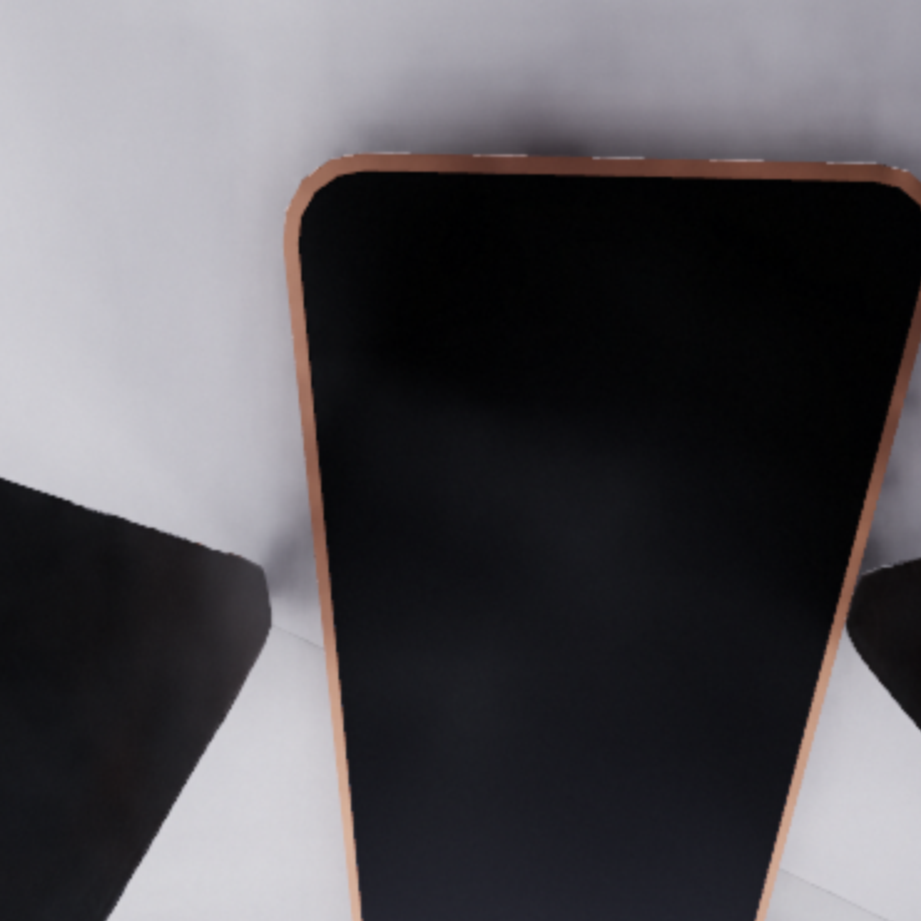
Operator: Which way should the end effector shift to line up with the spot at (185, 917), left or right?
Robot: Left.
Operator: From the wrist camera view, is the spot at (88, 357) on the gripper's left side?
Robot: Yes.
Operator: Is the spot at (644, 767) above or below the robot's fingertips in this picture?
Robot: Below.
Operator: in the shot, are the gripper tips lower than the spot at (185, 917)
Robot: No.
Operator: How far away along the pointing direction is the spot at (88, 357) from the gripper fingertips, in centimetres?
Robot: Approximately 0.6 cm.
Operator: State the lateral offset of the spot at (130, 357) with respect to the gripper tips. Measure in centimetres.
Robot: 6.1 cm to the left.
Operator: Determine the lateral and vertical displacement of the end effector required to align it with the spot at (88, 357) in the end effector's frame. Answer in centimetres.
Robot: 6.7 cm to the left, then 2.8 cm up.
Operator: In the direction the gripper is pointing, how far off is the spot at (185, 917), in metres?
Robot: Approximately 0.008 m.
